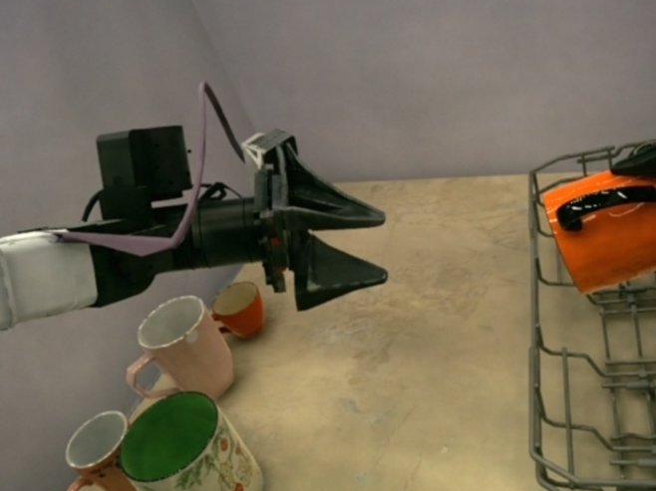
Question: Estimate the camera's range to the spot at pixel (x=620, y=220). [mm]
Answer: 464

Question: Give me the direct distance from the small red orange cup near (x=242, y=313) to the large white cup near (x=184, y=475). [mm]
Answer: 275

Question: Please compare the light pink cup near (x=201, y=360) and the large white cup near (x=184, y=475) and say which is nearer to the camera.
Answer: large white cup

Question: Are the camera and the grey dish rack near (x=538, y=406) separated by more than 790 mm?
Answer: No.

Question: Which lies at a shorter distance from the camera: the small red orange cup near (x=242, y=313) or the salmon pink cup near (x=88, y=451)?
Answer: salmon pink cup

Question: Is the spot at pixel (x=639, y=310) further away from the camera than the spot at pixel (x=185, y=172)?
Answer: Yes.

